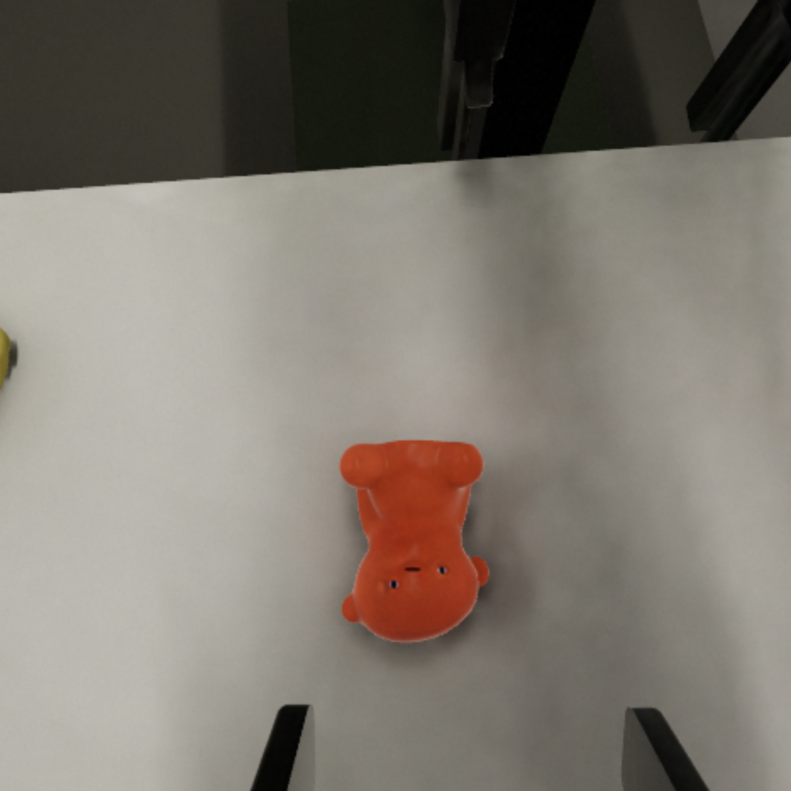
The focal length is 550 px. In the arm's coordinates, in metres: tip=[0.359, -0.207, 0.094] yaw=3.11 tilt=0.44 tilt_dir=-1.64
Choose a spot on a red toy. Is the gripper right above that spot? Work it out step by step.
Red toy: pixel (437, 576)
Going straight down, the gripper lands at: (437, 642)
Gap right in the image ≈ -0.002 m
Gap up in the image ≈ 0.029 m
Image right, in the arm's axes = (cos(yaw), sin(yaw)) = (cos(3.11), sin(3.11)) = (-1.000, 0.032)
Image up, in the arm's axes = (-sin(yaw), cos(yaw)) = (-0.032, -1.000)
Move = gap right × image right + gap up × image up = -0.002 × (-1.000, 0.032) + 0.029 × (-0.032, -1.000) = (0.001, -0.029) m
New position = tip + move = (0.359, -0.207) + (0.001, -0.029) = (0.360, -0.236) m
Length of the move = √(0.001² + (-0.029)²) = 0.029 m
Lined up (within 0.02 m)? 0.029 ≥ 0.02, so no
